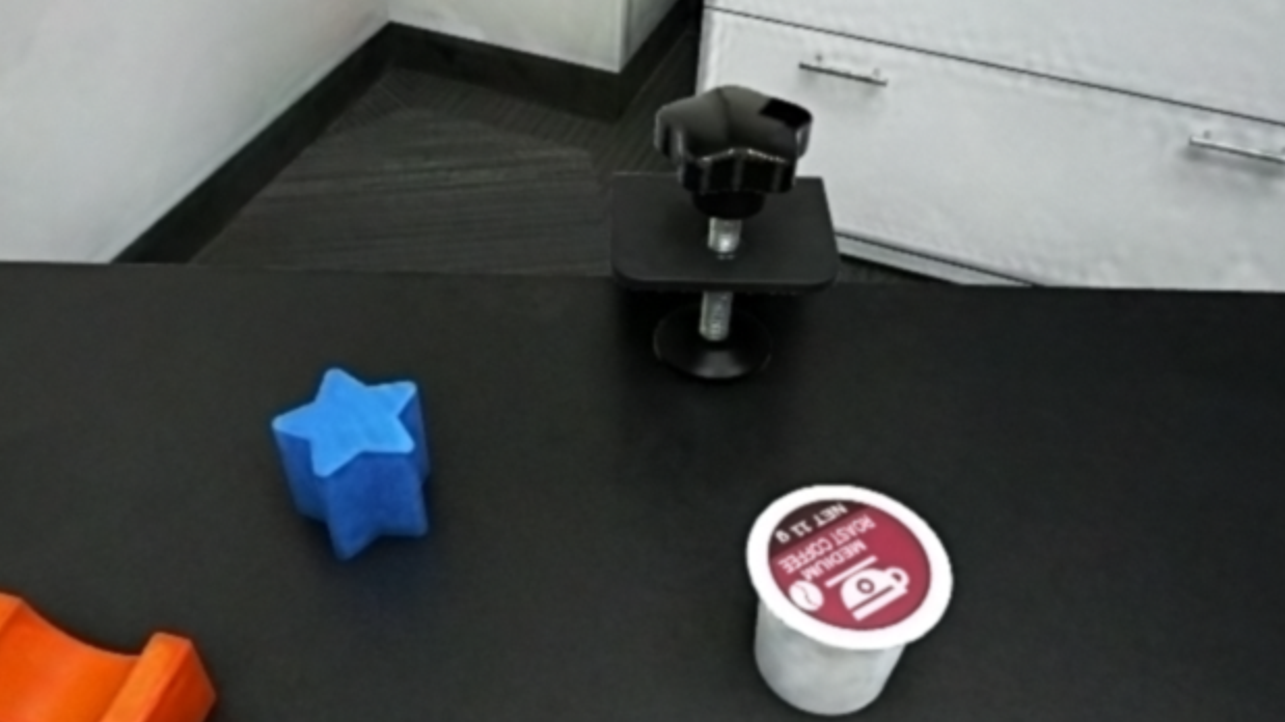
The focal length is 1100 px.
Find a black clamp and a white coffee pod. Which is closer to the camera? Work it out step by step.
Black clamp: pixel (733, 237), depth ≈ 36.1 cm
White coffee pod: pixel (843, 596), depth ≈ 27.0 cm
Depths: 27.0 < 36.1
Answer: white coffee pod
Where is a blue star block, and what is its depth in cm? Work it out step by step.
Location: (347, 457)
Endpoints: (333, 369), (382, 535)
Apparent size = √((382 - 333)² + (535 - 369)²) = 173 px
Physical size ≈ 5.3 cm
Distance from the camera = focal length · physical size / apparent size = 1100 · 5.3 / 173 = 33.7 cm
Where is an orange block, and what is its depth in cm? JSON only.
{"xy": [34, 696], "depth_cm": 28.8}
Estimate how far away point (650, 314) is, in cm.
41.3
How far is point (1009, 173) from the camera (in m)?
1.568
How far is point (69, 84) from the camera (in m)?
1.432
